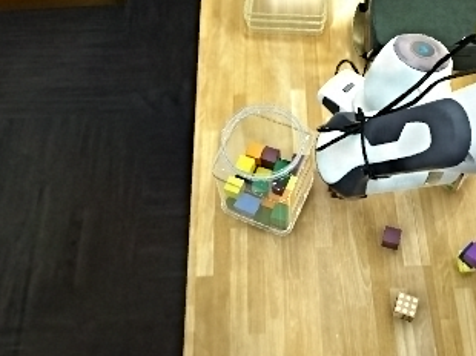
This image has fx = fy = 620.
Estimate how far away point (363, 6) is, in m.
1.211
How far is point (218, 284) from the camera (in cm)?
96.5
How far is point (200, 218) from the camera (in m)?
1.025
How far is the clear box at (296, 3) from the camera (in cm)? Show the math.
Actual span: about 15.7 cm
Endpoints: (244, 2), (326, 5)
Span in pixels = sqrt((326 - 244)^2 + (5 - 2)^2) = 82 px
Distance = focal length * actual span / span in pixels = 620 * 15.7 / 82 = 118.7 cm
